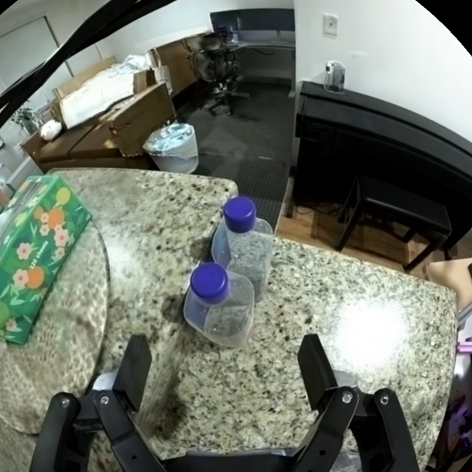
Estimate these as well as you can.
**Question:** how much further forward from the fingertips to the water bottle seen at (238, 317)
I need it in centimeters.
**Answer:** 5.3 cm

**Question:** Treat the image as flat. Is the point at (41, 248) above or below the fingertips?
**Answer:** Above

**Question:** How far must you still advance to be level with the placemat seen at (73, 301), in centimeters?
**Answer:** 9.7 cm

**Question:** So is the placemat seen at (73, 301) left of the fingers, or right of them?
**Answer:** Left

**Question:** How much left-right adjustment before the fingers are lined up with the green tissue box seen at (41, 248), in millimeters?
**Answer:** Left 237 mm

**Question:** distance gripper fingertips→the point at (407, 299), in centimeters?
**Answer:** 36.0 cm

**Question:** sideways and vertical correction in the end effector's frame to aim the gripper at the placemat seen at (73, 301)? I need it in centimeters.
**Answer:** Left 18.7 cm; down 5.8 cm

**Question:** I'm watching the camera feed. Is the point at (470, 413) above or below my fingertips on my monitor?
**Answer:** Below

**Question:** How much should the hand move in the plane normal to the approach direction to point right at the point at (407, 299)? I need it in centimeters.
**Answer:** Right 32.5 cm; down 9.1 cm

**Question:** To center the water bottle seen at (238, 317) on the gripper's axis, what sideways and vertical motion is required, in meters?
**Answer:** Right 0.015 m; down 0.033 m

